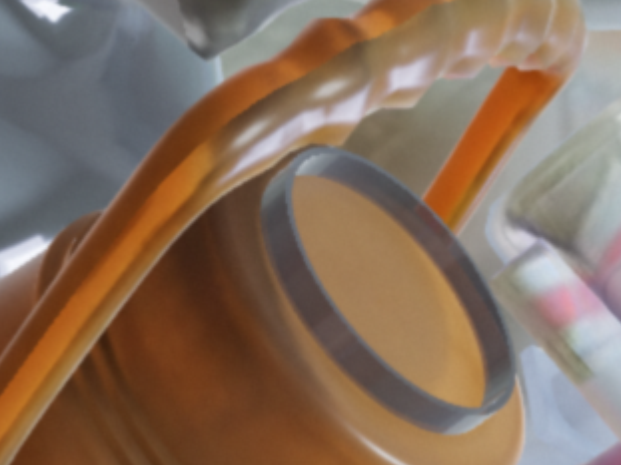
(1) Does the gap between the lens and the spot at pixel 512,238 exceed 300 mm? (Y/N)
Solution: Y.
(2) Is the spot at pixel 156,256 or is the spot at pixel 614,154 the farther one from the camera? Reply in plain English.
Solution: Between the spot at pixel 156,256 and the spot at pixel 614,154, the one lying at greater depth is the spot at pixel 614,154.
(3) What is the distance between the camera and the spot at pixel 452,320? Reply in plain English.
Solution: The depth at the spot at pixel 452,320 is 250 mm.
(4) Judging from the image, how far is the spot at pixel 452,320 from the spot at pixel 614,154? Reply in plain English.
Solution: The distance of the spot at pixel 452,320 from the spot at pixel 614,154 is about 356 mm.
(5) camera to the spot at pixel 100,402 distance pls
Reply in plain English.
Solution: The spot at pixel 100,402 appears at a camera distance of 230 mm.
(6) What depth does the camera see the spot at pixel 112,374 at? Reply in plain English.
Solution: The spot at pixel 112,374 is at a depth of 230 mm.
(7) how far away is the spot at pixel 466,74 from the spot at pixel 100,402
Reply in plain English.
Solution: The distance of the spot at pixel 100,402 from the spot at pixel 466,74 is about 46 mm.
